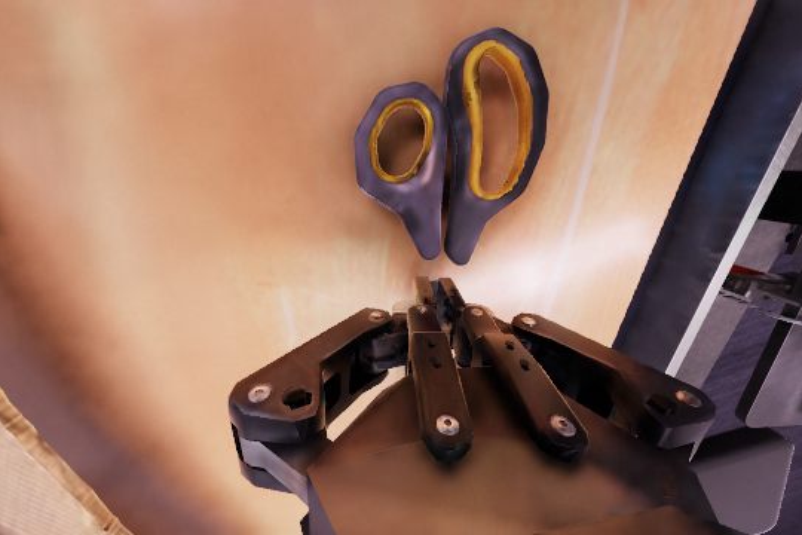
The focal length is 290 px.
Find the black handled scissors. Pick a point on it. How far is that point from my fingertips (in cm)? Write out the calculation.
Where the fingertips would meet: pixel (431, 295), depth ≈ 16.4 cm
Black handled scissors: pixel (467, 196), depth ≈ 13.8 cm
Ahead = object depth - fingertip depth = 13.8 - 16.4 = -2.6 cm
Right of the fingertips ≈ 1.4 cm
Down from the fingertips ≈ -4.8 cm
Distance = √(ahead² + right² + down²) = √((-2.6)² + 1.4² + (-4.8)²) = 5.6 cm
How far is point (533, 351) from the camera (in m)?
0.114
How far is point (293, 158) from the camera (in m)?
0.147
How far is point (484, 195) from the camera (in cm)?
13.7
